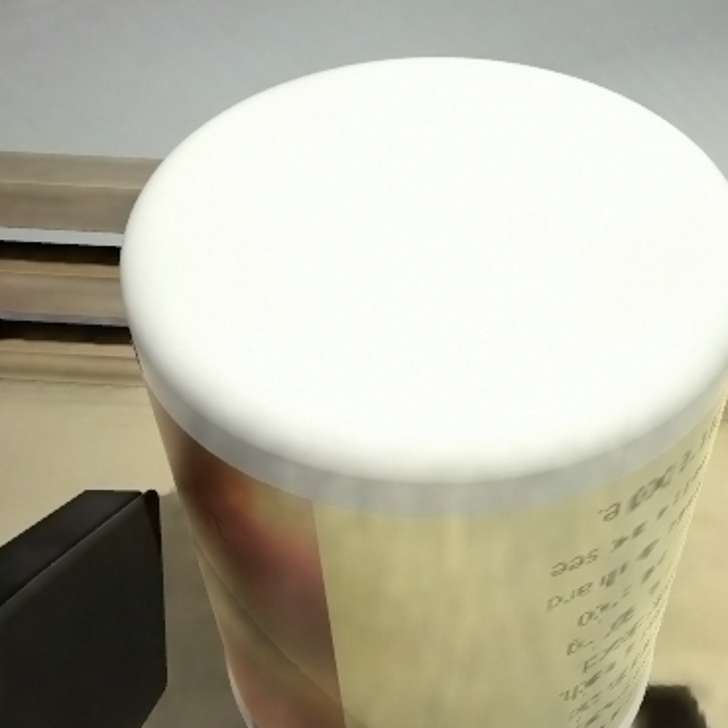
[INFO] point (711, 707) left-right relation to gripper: right
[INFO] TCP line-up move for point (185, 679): left 5cm, down 3cm
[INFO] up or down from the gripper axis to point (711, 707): down
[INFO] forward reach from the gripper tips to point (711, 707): 4cm
